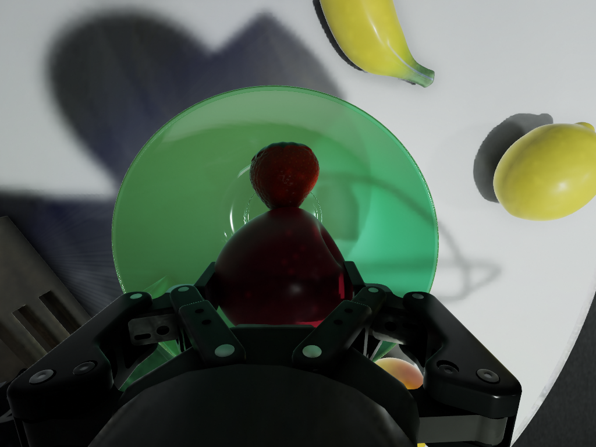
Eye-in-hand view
Q: Depth estimate for the surface at (553, 281), please. Answer in centimeters.
A: 23.3
Q: Checking: how far is the toy lemon near (536, 171) from my camera right now (centimeters)?
A: 16.8
Q: closer one? the surface at (93, 278) / the yellow banana near (354, 26)
A: yellow banana near (354, 26)
Q: Estimate how far from the lens the surface at (18, 405) is. Answer in centimeters.
A: 7.9
Q: What's farther from the viewpoint: the surface at (237, 261) or the surface at (107, 87)?
A: surface at (107, 87)
Q: Give me the depth of the surface at (461, 337). Answer in centimeters.
A: 10.1
